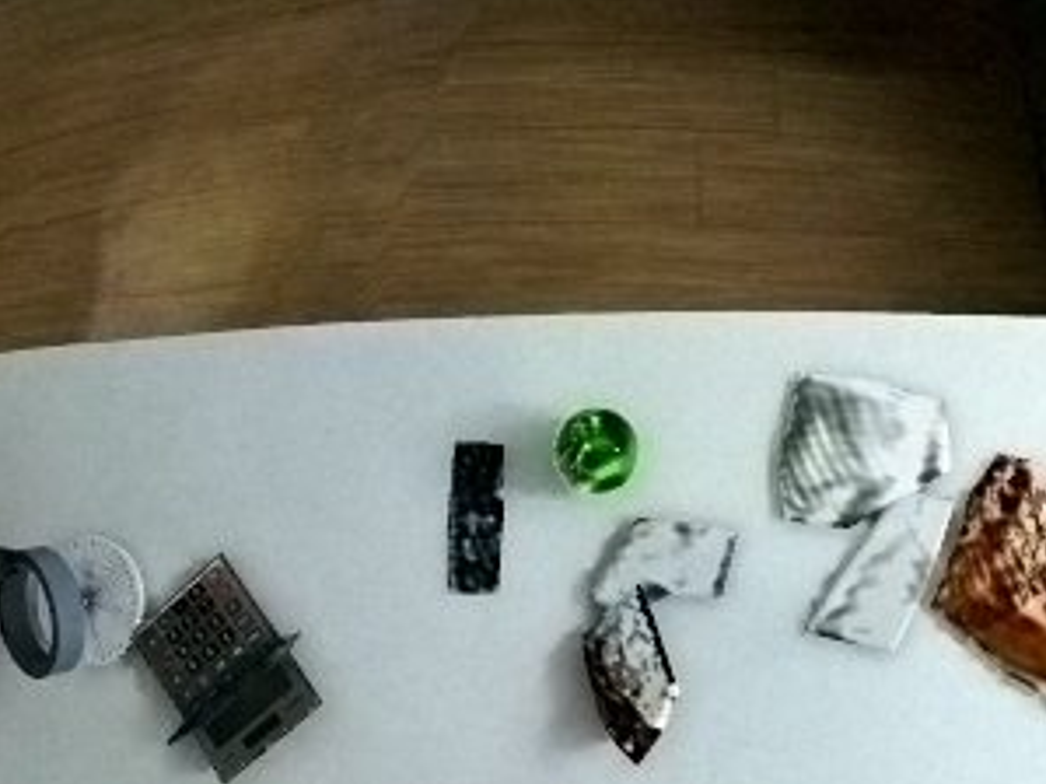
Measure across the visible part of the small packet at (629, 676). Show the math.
Real size ~ 9.8 cm
Edges: (608, 612), (652, 744)
Size in pixels = sqrt((652 - 608)**2 + (744 - 612)**2) = 139 px
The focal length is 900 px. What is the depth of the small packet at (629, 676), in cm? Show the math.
Distance from the camera = focal length * real size / size in pixels = 900 * 9.8 / 139 = 63.5 cm
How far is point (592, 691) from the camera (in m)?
0.613
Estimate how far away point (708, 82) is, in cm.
149.8
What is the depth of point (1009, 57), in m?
1.518
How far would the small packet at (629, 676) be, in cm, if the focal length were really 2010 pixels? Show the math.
Distance from the camera = focal length * real size / size in pixels = 2010 * 9.8 / 139 = 141.7 cm
